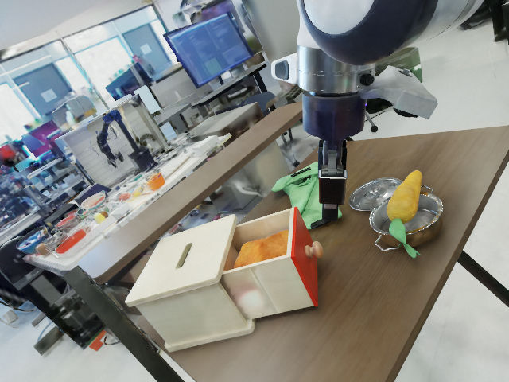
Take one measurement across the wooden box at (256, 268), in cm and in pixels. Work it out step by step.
Real size ~ 27.0 cm
Opposite edges: (137, 309), (321, 246)
Size in the image = sqrt((321 - 137)**2 + (309 - 246)**2) = 194 px
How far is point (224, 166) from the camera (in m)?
0.729
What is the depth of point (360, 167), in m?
0.729
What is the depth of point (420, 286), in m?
0.415
